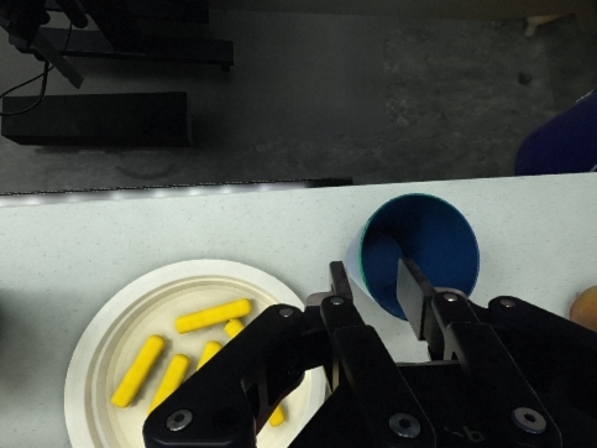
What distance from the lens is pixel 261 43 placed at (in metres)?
1.235

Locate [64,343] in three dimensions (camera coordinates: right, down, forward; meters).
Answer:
(-0.164, 0.084, 0.252)

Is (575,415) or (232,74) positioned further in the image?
(232,74)

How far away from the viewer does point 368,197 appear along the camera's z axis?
0.958 feet

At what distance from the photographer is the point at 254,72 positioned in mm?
1219

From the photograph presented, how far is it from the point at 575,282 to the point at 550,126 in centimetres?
113.0

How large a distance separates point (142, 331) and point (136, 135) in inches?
35.01

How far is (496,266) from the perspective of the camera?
29.9cm

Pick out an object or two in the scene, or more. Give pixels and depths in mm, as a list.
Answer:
- yellow toy chip (122, 391): 241 mm

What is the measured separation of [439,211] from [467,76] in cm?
137.2

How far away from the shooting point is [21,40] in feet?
1.430

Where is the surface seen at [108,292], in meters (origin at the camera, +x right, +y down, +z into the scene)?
(-0.138, 0.050, 0.259)

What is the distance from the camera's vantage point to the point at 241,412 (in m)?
0.076

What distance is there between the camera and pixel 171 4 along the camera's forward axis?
103.9cm

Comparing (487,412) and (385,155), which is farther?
(385,155)

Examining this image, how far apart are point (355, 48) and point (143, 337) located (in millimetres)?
1300

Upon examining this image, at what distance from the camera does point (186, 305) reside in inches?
10.32

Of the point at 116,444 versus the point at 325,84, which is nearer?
the point at 116,444
